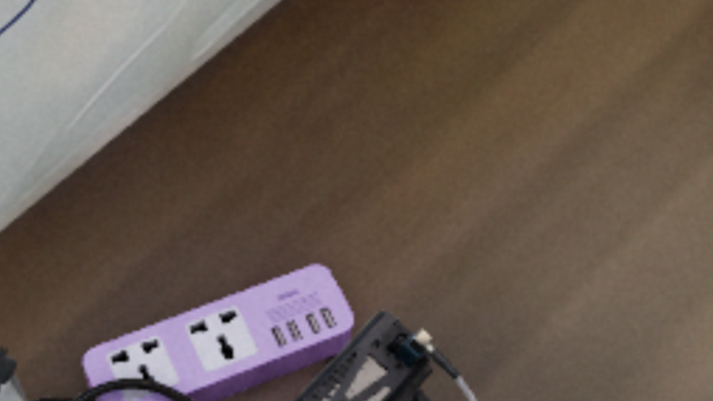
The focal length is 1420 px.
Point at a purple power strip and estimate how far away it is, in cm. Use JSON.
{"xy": [195, 357], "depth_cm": 83.2}
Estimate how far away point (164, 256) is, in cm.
89.4
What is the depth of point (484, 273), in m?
0.895
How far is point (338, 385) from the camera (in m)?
0.641
